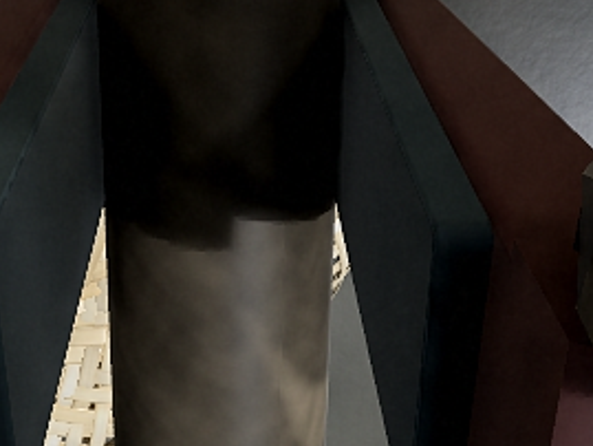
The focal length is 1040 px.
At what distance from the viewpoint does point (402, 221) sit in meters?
0.063

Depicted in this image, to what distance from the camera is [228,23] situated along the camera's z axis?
0.291 ft

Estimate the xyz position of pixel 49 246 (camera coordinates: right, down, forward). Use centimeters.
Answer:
(-1.7, 0.2, 6.9)

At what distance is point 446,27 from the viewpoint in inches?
3.30

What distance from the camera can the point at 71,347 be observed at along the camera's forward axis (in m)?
0.352

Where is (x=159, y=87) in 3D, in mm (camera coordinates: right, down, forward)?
(-12, -12, 91)

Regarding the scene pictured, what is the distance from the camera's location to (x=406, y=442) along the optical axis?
61mm

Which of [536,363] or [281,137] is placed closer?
[536,363]

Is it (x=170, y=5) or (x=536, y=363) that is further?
(x=170, y=5)

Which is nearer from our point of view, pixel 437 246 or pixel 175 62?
pixel 437 246

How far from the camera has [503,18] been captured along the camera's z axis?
50.7cm

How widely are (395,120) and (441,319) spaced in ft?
0.055

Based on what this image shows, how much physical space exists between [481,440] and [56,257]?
33mm

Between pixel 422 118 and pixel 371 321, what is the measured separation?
16mm

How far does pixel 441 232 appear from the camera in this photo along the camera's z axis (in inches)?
2.09

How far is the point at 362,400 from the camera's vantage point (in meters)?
0.554

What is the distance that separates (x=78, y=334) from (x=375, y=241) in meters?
0.290

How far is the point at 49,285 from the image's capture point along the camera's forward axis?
0.069 metres

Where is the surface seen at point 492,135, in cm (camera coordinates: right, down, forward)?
(1.2, -0.5, 6.3)

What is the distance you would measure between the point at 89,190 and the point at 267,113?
17 mm

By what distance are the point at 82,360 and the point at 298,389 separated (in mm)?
265
